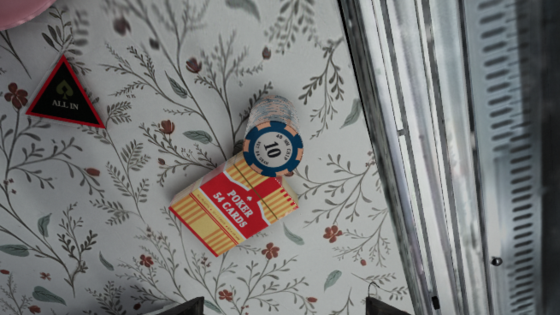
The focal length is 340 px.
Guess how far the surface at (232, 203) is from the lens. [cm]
~29.4 centimetres

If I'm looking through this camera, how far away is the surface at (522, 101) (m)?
~0.277 metres

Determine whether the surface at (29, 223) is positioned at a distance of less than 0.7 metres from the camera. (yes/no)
yes

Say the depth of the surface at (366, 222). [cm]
~33.0 centimetres

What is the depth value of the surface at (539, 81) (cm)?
~27.1 centimetres

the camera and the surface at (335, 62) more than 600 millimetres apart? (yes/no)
no

